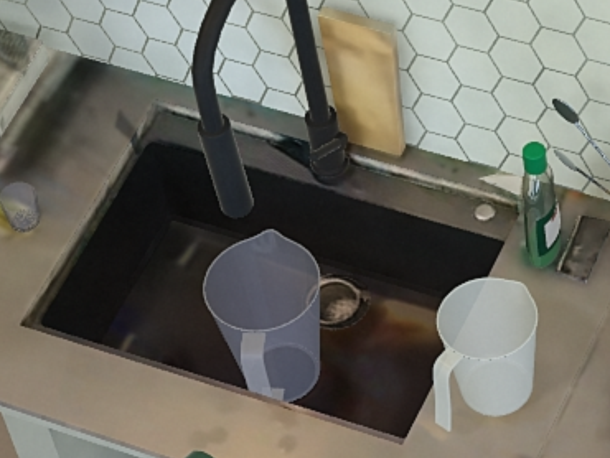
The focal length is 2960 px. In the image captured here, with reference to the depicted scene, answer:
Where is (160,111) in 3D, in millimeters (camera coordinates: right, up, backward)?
(-209, 171, -4295)

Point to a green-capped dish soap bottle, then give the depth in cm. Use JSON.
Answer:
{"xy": [536, 236], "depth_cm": 394.5}

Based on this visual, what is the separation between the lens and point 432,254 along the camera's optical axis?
13.708 feet

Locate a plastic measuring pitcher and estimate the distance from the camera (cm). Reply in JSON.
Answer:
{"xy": [279, 340], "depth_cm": 401.4}

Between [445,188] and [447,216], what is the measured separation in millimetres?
47

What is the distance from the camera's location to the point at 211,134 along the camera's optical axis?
149.17 inches

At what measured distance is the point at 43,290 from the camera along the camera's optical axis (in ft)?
13.477

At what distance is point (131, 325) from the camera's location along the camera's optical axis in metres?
4.292

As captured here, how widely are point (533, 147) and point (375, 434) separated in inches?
16.98

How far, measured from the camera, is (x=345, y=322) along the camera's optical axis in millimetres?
4244

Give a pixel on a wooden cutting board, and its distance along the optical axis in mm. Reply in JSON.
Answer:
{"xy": [363, 63], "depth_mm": 4021}

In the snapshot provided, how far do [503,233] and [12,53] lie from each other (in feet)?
2.567

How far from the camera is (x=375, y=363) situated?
13.759 ft

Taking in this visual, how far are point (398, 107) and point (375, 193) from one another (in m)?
0.143

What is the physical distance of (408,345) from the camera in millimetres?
4205

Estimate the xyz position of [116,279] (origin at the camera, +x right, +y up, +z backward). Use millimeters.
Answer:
(-274, -73, -4289)

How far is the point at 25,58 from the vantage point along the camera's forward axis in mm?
4305
